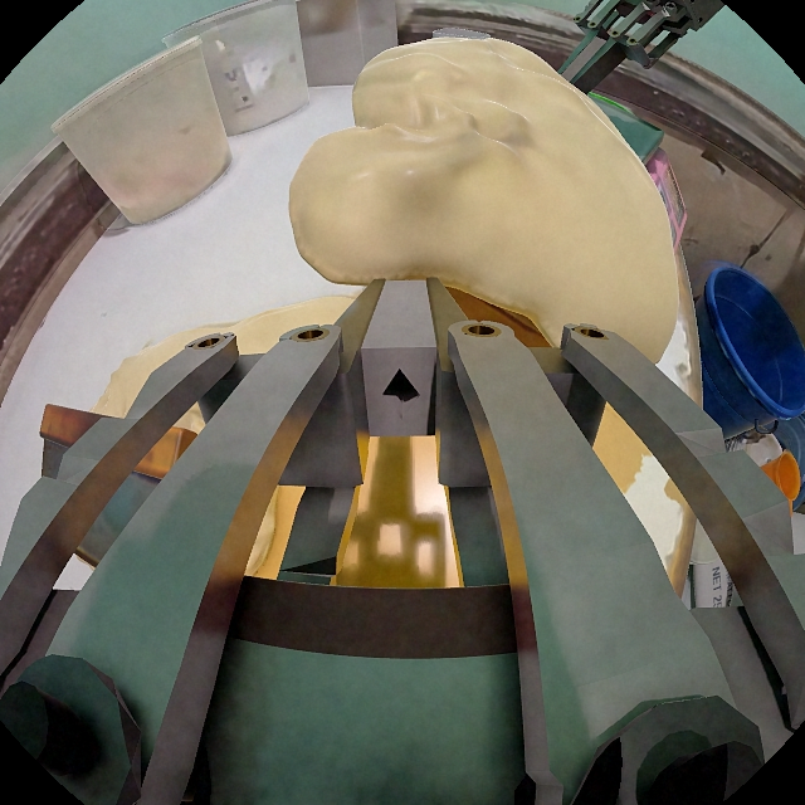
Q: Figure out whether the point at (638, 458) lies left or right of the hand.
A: right
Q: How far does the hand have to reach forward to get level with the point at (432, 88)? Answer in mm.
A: 56 millimetres
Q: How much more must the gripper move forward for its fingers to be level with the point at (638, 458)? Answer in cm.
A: 7.6 centimetres
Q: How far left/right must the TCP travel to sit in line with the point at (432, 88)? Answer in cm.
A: 1.0 centimetres to the right
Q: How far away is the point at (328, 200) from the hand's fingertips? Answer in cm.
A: 4.6 centimetres
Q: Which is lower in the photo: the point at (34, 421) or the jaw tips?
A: the point at (34, 421)
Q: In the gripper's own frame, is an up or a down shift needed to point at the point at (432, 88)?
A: up
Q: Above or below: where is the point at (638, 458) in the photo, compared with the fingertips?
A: below
